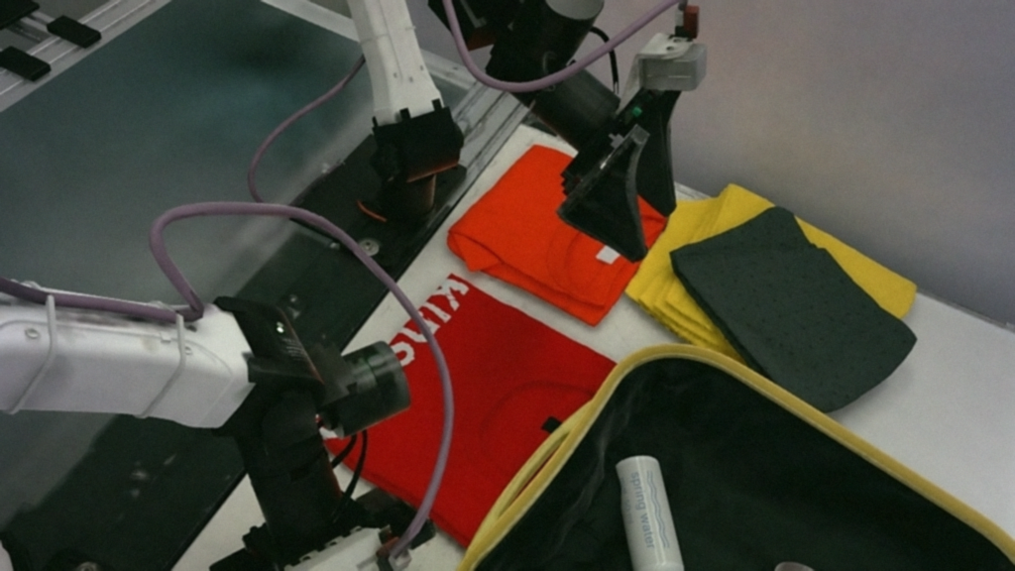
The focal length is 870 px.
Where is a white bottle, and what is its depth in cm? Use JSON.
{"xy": [636, 491], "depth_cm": 79.2}
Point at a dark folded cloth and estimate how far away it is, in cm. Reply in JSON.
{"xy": [853, 350], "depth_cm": 96.8}
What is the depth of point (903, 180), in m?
1.068
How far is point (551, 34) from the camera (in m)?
0.659
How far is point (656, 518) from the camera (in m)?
0.774
